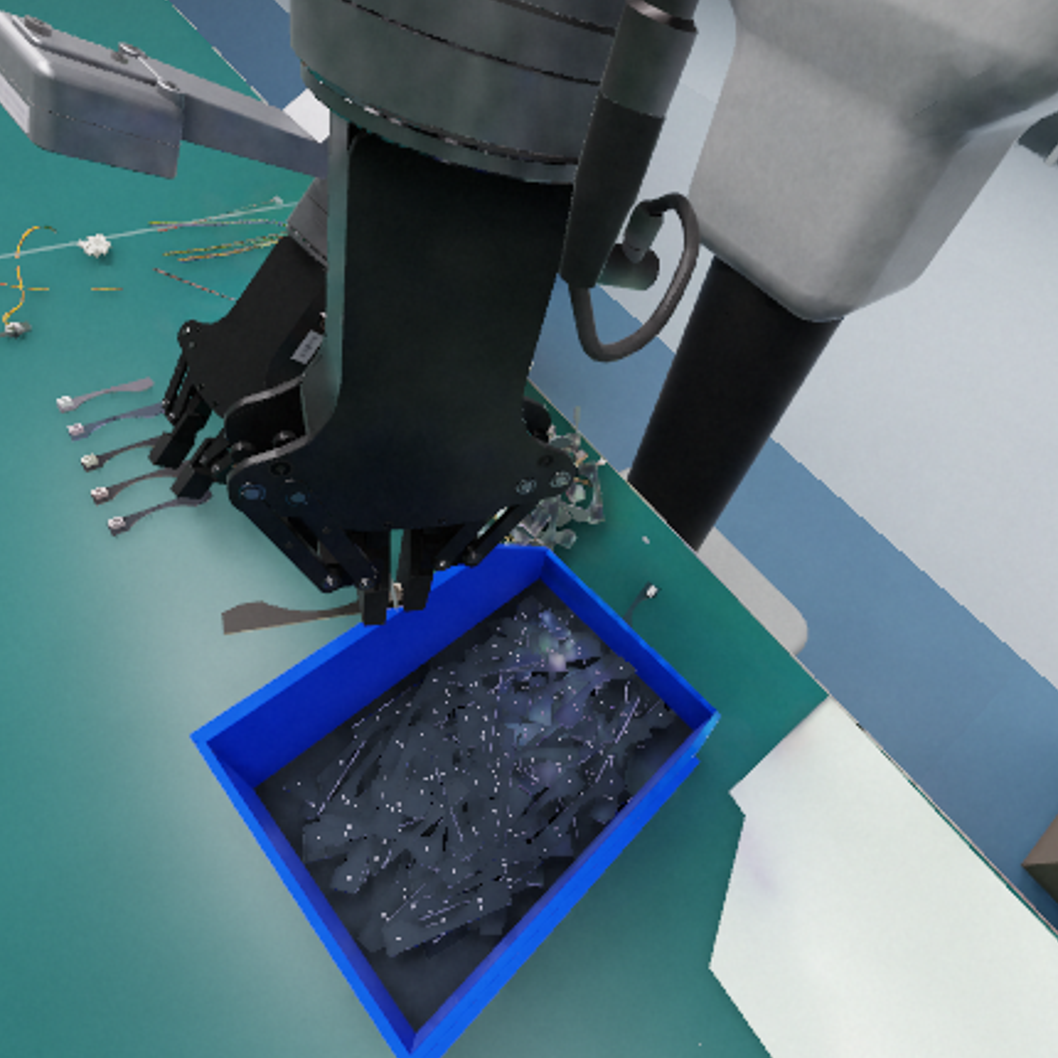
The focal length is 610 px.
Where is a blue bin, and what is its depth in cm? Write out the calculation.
Location: (444, 805)
Edges: (302, 910), (671, 667)
Size in pixels = sqrt((671 - 302)**2 + (910 - 667)**2) = 442 px
Real size ~ 18.8 cm
Depth = focal length * real size / size in pixels = 610 * 18.8 / 442 = 25.9 cm
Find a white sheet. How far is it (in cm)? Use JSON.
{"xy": [877, 938], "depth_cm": 29.4}
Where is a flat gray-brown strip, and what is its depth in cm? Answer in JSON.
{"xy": [271, 613], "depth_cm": 19.6}
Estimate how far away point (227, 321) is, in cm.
32.4
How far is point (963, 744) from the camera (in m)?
1.279
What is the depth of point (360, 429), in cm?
13.9
